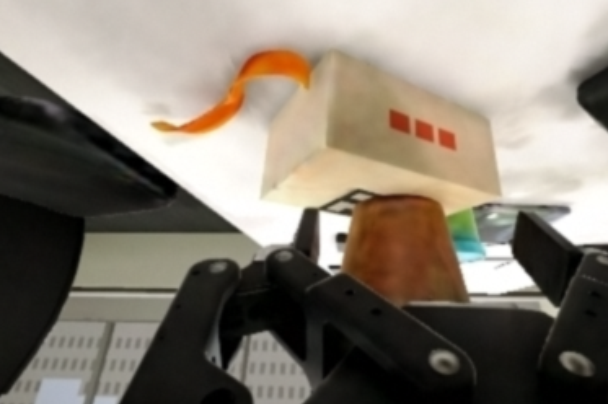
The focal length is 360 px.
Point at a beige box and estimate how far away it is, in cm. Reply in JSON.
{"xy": [390, 127], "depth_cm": 19.9}
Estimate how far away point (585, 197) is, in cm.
41.3
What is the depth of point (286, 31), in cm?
18.7
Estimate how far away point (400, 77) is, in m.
0.22
